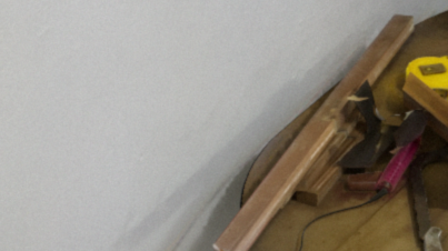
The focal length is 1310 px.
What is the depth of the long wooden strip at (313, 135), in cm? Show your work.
Actual size ≈ 4.2 cm
Opposite edges: (303, 128), (325, 145)
Size in pixels = √((325 - 303)² + (145 - 128)²) = 28 px
Distance from the camera = focal length · actual size / size in pixels = 1310 · 4.2 / 28 = 196.5 cm
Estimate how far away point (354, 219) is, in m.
1.924
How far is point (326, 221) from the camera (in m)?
1.920
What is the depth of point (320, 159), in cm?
196.7
